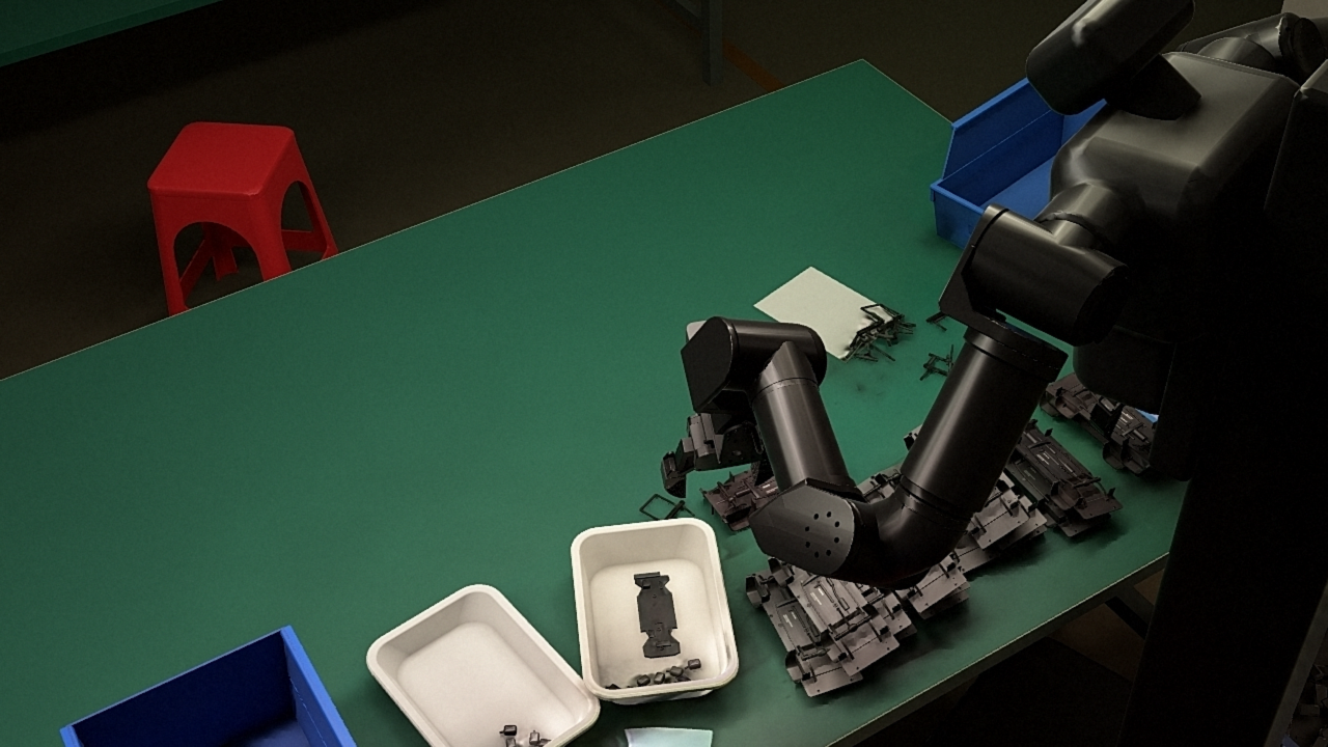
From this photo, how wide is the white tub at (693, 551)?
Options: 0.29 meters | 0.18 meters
0.18 meters
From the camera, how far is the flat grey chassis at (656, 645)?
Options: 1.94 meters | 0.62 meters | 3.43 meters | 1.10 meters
1.94 meters
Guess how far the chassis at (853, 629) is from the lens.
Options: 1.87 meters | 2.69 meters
1.87 meters
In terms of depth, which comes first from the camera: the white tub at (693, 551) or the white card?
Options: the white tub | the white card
the white tub
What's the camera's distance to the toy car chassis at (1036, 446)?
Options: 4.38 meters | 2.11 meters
2.11 meters
